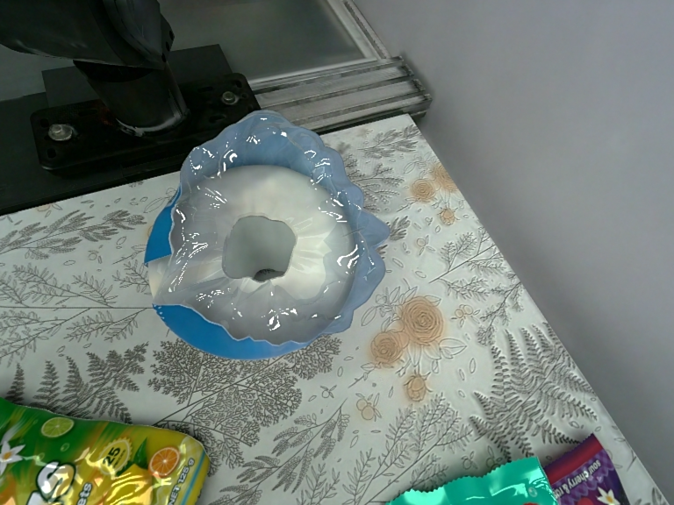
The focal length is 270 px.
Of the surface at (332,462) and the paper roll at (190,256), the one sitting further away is the surface at (332,462).
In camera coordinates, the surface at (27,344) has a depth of 0.20 meters.
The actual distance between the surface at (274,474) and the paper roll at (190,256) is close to 0.17 meters.
